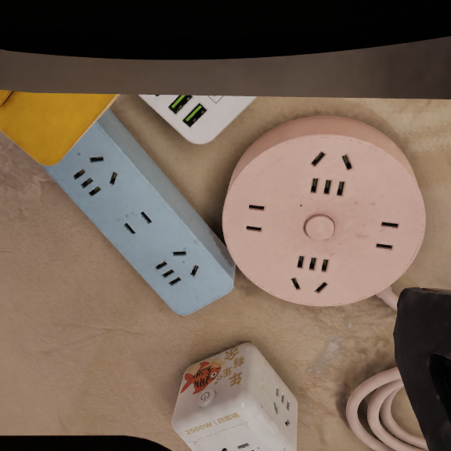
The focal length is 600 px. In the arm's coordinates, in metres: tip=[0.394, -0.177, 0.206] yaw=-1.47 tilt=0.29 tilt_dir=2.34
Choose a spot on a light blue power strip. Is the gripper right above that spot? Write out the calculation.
Light blue power strip: at (117, 179)
Where the gripper would land: (251, 58)
Gap right in the image ≈ -0.066 m
Gap up in the image ≈ -0.067 m
Image right, in the arm's axes = (cos(yaw), sin(yaw)) = (cos(-1.47), sin(-1.47)) = (0.101, -0.995)
Image up, in the arm's axes = (-sin(yaw), cos(yaw)) = (0.995, 0.101)
Move = gap right * image right + gap up * image up = -0.066 * (0.101, -0.995) + (-0.067) * (0.995, 0.101) = (-0.073, 0.059) m
New position = tip + move = (0.394, -0.177) + (-0.073, 0.059) = (0.321, -0.118) m
Distance to move = sqrt((-0.073)^2 + 0.059^2) = 0.094 m
Lined up (within 0.02 m)? 0.094 >= 0.02, so no
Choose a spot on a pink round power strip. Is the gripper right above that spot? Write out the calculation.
Pink round power strip: at (337, 229)
Where the gripper would land: (251, 58)
Gap right in the image ≈ 0.050 m
Gap up in the image ≈ -0.081 m
Image right, in the arm's axes = (cos(yaw), sin(yaw)) = (cos(-1.47), sin(-1.47)) = (0.101, -0.995)
Image up, in the arm's axes = (-sin(yaw), cos(yaw)) = (0.995, 0.101)
Move = gap right * image right + gap up * image up = 0.050 * (0.101, -0.995) + (-0.081) * (0.995, 0.101) = (-0.076, -0.058) m
New position = tip + move = (0.394, -0.177) + (-0.076, -0.058) = (0.318, -0.235) m
Distance to move = sqrt((-0.076)^2 + (-0.058)^2) = 0.096 m
Lined up (within 0.02 m)? 0.096 >= 0.02, so no
